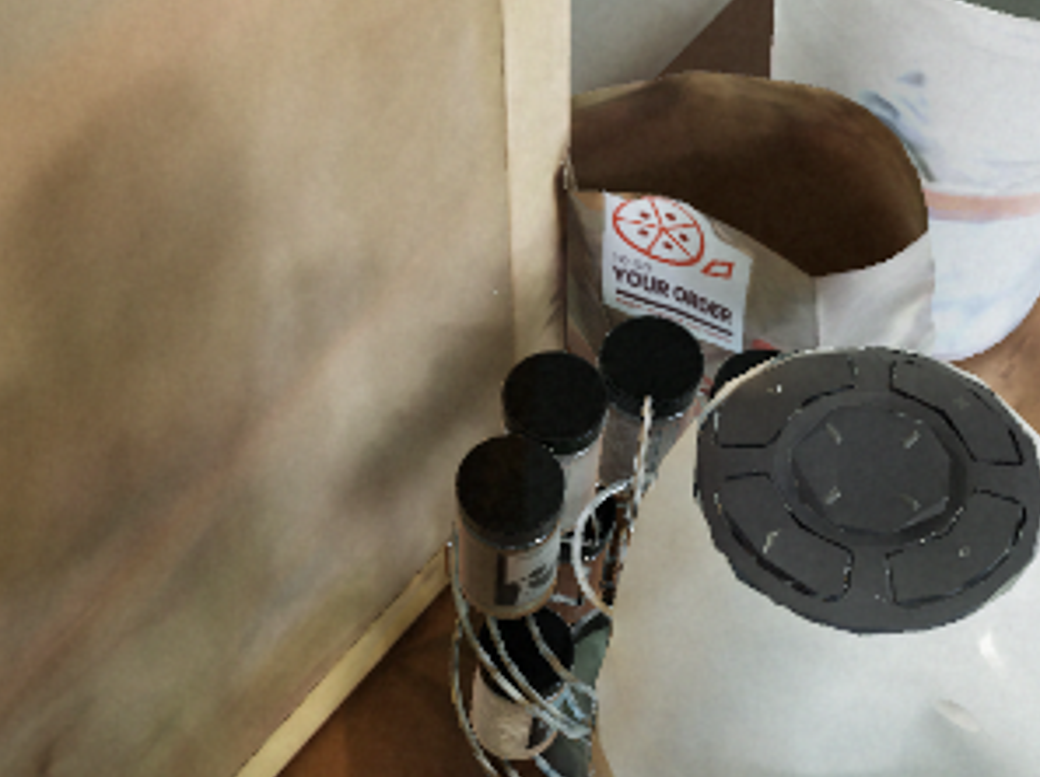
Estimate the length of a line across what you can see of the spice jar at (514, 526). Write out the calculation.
Real size ≈ 4.1 cm
Endpoints: (459, 526), (559, 526)
Apparent size = 559 − 459 = 100 px
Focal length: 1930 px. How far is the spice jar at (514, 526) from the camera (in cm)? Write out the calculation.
Distance from the camera = focal length × real size / apparent size = 1930 × 4.1 / 100 = 79.1 cm
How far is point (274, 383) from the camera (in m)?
0.737
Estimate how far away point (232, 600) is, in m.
0.805
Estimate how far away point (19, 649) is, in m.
0.682
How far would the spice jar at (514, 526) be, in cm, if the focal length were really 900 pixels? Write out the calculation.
Distance from the camera = focal length × real size / apparent size = 900 × 4.1 / 100 = 36.9 cm
